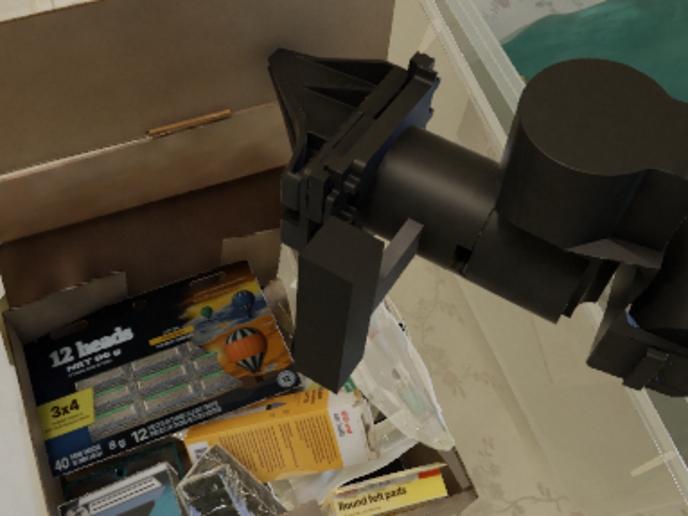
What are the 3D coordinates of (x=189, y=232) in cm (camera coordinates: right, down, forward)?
(-14.0, -2.3, 69.8)

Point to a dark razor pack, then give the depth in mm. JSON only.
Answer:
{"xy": [124, 365], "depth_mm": 608}

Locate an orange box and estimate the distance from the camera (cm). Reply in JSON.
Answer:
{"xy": [322, 421], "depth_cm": 56.6}

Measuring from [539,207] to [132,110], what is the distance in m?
0.241

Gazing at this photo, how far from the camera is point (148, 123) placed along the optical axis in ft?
1.484

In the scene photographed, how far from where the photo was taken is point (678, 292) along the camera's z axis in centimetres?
34.1

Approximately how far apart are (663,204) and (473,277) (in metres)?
0.098

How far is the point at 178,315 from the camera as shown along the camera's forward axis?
635mm

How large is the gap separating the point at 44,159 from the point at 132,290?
0.258 meters

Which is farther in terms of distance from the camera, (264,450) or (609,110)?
(264,450)

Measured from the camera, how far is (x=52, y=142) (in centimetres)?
43.0

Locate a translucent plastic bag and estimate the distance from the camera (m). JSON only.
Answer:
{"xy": [388, 367], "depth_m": 0.579}

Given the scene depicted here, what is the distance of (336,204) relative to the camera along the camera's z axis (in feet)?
1.186

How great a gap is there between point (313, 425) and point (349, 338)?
0.799 feet

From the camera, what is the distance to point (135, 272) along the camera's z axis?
68.1cm

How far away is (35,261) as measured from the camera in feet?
2.133

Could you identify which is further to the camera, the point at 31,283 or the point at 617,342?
the point at 31,283

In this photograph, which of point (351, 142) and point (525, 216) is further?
point (351, 142)

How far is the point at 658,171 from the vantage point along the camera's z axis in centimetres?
28.8

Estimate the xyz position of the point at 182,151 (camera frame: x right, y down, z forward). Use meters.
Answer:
(-0.110, -0.072, 0.525)
